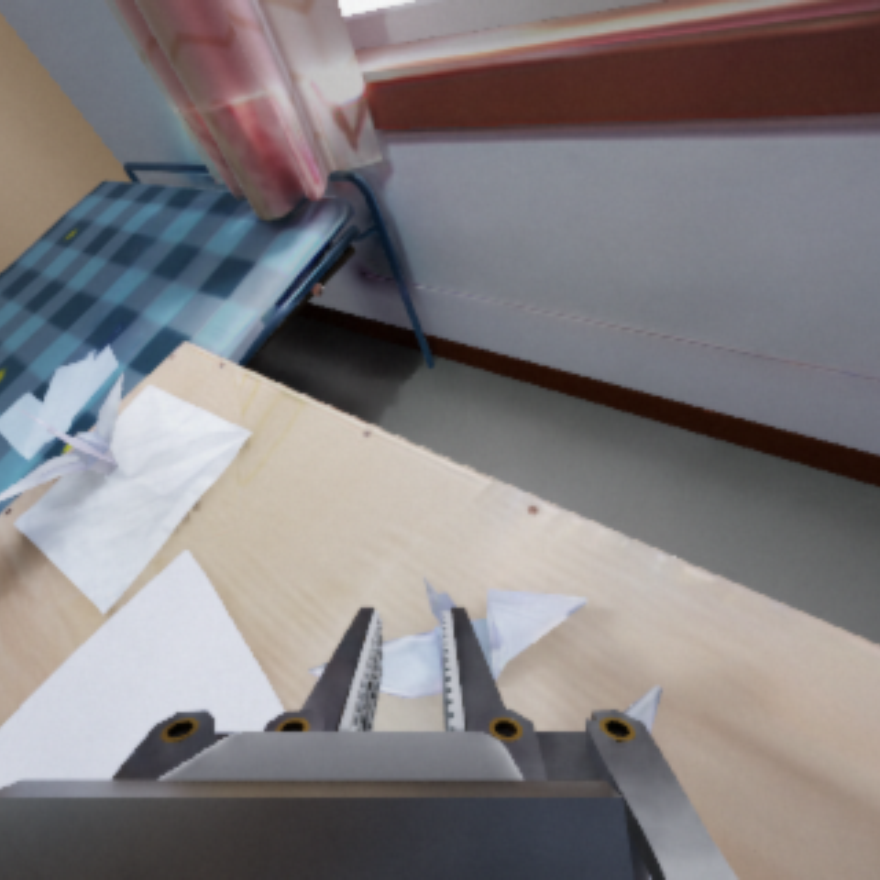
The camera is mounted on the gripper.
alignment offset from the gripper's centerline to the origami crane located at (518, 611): 0.055m to the right, then 0.032m down.
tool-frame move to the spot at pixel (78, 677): 0.286m to the left, then 0.138m down, then 0.209m forward.
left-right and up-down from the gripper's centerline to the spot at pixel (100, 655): 0.272m to the left, then 0.123m down.
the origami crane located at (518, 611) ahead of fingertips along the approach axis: 0.097m.
